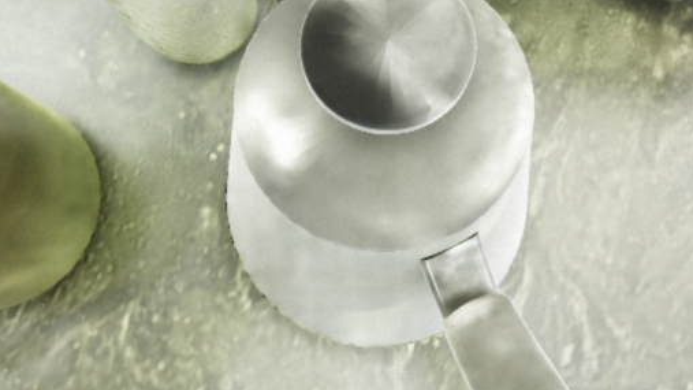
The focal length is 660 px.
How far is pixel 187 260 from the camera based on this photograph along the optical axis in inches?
13.30

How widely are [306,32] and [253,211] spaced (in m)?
0.082

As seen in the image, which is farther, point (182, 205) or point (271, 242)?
point (182, 205)

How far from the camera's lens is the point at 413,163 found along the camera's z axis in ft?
0.592

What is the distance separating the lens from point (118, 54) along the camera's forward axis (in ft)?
1.176

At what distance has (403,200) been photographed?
0.179 m

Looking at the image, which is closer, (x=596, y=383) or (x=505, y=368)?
(x=505, y=368)

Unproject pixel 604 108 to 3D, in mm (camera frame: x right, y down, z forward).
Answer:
(136, -45, 345)

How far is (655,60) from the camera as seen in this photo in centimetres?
34.9

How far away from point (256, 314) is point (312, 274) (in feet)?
0.399

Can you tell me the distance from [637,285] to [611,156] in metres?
0.066

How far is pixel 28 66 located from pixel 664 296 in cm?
35.5

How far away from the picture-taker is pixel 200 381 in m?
0.327

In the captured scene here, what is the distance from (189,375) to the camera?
0.328 metres

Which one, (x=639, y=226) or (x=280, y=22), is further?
(x=639, y=226)

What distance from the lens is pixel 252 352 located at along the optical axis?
1.079ft

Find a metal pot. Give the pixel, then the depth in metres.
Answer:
(268, 251), 0.235 metres

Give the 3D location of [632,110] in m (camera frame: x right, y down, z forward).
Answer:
(0.150, -0.045, 0.345)
